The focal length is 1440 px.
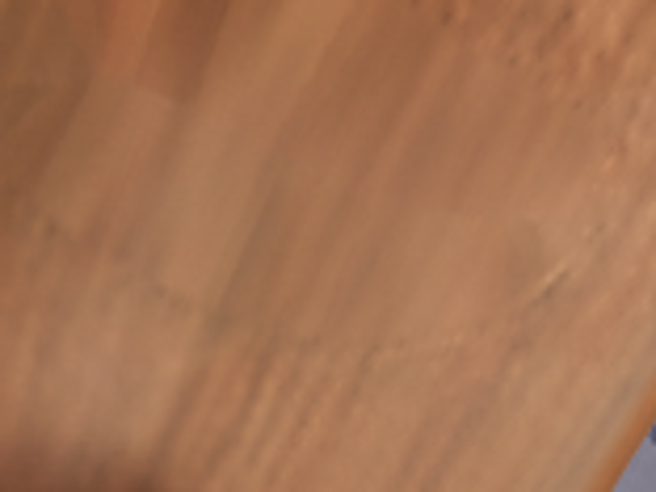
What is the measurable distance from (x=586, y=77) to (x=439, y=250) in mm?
27

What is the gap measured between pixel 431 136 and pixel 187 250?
0.033 metres

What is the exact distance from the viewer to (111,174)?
0.587 feet

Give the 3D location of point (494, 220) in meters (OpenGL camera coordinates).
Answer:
(0.020, 0.003, -0.185)

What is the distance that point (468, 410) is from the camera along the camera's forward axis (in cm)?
19.4

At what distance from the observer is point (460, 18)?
17.6 centimetres

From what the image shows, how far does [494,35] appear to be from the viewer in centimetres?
17.7

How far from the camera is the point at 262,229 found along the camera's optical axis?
0.183m

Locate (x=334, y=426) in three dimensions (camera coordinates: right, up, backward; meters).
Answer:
(0.001, -0.024, -0.193)

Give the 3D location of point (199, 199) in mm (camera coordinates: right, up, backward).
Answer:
(-16, 6, -181)

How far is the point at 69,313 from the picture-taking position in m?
0.185

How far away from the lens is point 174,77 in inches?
6.90

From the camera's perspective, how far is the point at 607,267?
18.8 cm

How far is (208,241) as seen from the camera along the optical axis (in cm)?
18.3
